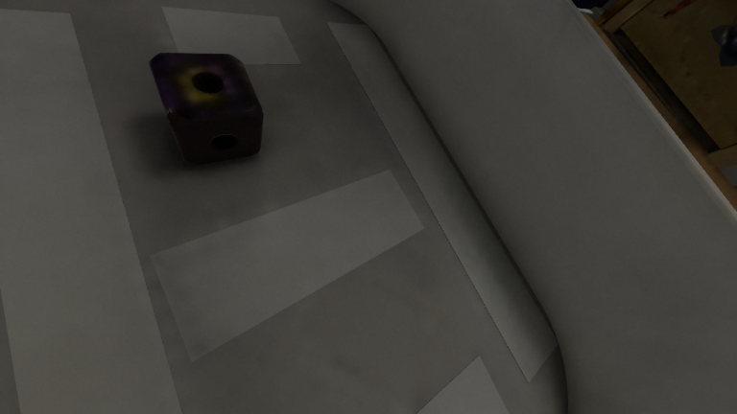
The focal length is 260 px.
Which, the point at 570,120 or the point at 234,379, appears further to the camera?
the point at 570,120

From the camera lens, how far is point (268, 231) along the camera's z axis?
12.9 centimetres

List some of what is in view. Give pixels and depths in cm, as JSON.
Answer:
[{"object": "dark purple block", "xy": [210, 103], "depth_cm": 10.5}]

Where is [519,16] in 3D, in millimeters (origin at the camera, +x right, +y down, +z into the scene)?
(86, -109, 148)

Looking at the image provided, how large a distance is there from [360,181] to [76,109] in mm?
137

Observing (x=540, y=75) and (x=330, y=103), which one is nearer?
(x=540, y=75)

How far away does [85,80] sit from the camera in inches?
4.83

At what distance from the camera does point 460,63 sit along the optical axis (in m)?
0.182

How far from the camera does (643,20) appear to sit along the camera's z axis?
0.550 m

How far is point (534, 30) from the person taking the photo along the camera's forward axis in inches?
5.69

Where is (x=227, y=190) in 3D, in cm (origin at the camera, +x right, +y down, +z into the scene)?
(-7.0, -0.8, 12.9)

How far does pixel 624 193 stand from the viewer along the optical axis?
13.4cm

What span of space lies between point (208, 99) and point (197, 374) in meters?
0.108

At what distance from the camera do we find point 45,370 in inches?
3.33

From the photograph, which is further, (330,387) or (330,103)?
(330,103)

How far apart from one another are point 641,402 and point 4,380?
0.882 feet

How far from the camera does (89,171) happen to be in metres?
0.110

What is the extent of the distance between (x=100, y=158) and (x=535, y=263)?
0.248m
